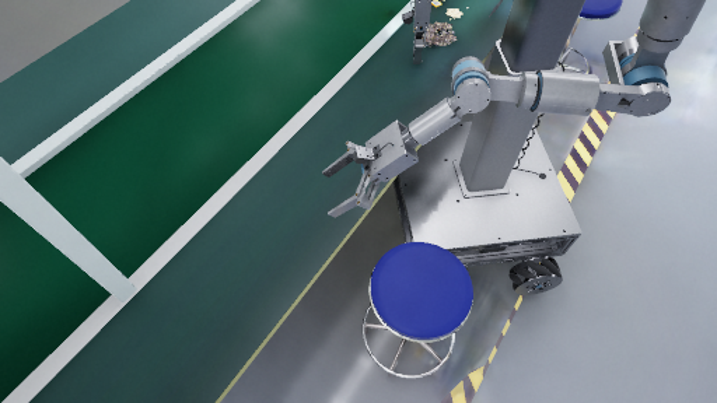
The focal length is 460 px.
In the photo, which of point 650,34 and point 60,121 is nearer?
point 650,34

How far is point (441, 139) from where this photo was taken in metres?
1.814

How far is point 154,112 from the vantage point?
131.5cm

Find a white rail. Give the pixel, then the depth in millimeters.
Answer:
(164, 251), 1054 millimeters

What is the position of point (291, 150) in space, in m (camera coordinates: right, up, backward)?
(-0.175, 0.135, -1.216)

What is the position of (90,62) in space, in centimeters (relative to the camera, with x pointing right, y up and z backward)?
(-81.5, 42.3, -140.2)

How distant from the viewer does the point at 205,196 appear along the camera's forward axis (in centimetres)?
115.9

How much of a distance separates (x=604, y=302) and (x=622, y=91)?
4.165 ft

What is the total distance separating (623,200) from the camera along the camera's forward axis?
2046 millimetres

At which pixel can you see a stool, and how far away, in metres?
(436, 305), 1.276 metres

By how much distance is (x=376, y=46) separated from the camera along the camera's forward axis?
1443mm

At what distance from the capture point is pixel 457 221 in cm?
160.9

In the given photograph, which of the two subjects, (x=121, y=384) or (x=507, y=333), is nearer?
(x=121, y=384)

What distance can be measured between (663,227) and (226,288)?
186.3 centimetres

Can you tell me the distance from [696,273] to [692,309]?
17.0cm

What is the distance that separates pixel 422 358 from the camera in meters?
1.672

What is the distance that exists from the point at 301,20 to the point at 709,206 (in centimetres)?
190.7

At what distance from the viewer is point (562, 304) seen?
178.5cm

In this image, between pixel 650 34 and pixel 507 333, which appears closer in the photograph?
pixel 650 34
